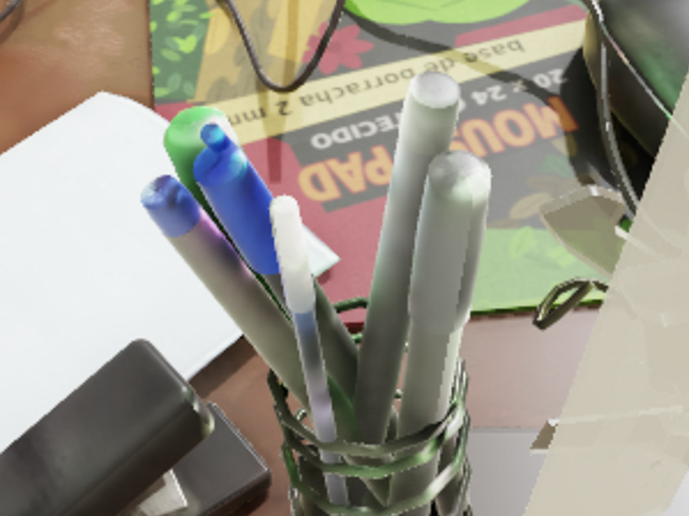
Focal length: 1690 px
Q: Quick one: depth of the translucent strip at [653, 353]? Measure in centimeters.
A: 32.2cm
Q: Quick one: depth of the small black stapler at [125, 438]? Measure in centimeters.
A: 37.2cm
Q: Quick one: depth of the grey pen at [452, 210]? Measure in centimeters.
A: 27.9cm
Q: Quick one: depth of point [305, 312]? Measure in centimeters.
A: 30.3cm
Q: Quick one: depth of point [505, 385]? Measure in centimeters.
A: 44.1cm
